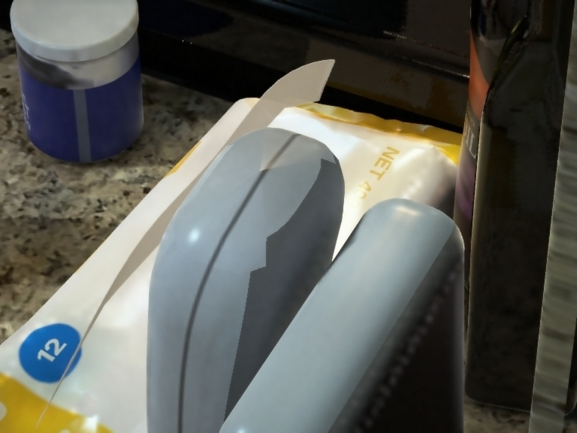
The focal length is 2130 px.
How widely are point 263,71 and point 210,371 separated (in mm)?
614

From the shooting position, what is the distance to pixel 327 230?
56.7 cm

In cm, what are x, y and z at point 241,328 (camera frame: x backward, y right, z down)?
(-54.9, -1.2, 2.9)

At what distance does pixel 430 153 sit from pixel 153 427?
1.600 feet

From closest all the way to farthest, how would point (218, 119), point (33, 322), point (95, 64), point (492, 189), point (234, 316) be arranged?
point (234, 316) → point (492, 189) → point (33, 322) → point (95, 64) → point (218, 119)

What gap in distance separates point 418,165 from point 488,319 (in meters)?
0.110

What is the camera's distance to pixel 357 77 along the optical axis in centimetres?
112.7

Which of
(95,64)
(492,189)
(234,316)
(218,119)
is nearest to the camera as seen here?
(234,316)

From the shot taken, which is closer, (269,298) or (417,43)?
(269,298)

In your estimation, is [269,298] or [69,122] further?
[69,122]

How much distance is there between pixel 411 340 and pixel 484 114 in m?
0.363

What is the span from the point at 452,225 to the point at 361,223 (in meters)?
0.024

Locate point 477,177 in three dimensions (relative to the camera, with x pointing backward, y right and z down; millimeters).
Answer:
(-920, 82, -17)

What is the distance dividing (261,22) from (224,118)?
7.3 centimetres

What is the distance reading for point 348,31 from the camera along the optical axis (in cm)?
112.4

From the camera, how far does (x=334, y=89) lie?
1147 millimetres

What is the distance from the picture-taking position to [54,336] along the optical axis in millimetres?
980

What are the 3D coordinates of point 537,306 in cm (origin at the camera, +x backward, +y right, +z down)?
(-96.0, 11.2, 4.0)

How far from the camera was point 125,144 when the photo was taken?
1.143m

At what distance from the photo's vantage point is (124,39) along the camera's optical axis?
3.597 feet

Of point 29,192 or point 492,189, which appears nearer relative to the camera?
point 492,189

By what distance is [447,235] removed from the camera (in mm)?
559

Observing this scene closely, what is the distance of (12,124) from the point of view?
45.90 inches
